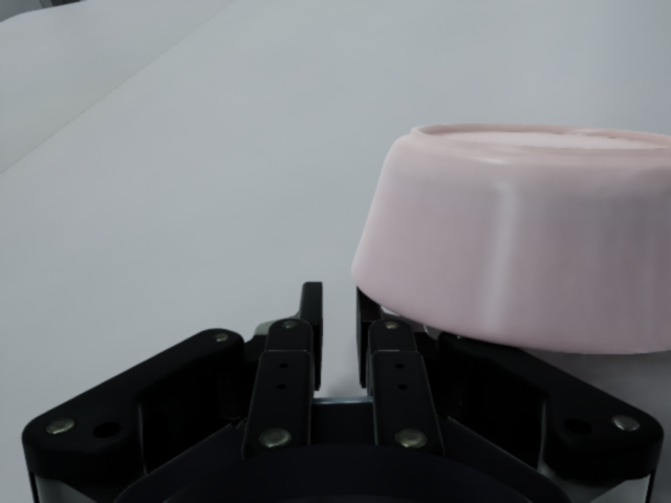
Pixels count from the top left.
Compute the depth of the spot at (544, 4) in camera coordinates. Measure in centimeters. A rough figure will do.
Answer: 49 cm.
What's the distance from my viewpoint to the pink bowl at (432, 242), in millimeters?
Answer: 164 mm.
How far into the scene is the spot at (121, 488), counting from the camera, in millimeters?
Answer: 117 mm.
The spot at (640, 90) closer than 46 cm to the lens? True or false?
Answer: True.
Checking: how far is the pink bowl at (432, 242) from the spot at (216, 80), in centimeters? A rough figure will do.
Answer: 42 cm.
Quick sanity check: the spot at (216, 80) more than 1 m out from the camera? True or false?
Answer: False.
